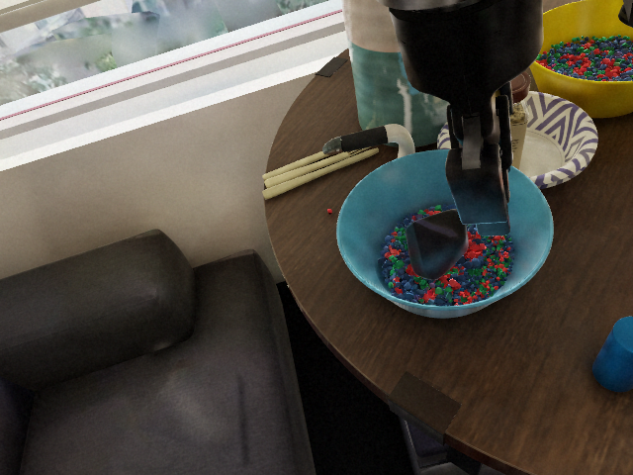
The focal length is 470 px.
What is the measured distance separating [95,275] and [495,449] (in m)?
1.09

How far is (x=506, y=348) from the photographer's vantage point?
379 millimetres

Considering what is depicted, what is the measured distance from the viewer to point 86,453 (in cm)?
109.3

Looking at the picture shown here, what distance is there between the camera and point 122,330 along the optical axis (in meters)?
1.14

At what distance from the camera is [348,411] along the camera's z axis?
141.6cm

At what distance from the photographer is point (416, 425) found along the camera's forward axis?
0.37 m

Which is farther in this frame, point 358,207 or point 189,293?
point 189,293

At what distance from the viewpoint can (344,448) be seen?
4.428 ft

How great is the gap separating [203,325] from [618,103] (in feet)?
3.49

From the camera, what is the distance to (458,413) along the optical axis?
35.6 centimetres

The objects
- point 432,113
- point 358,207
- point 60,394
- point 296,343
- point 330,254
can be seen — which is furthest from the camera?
point 296,343

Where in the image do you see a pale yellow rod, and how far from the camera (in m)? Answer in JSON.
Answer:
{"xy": [269, 181], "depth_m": 0.563}

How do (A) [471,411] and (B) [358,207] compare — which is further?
(B) [358,207]

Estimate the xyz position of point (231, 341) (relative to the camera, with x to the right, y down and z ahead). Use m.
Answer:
(-0.219, 0.270, 1.210)

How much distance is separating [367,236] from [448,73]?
0.22 metres

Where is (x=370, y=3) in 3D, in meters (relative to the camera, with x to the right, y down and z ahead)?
(0.051, -0.221, 0.441)

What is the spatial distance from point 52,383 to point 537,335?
1264mm

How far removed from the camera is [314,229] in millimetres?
506
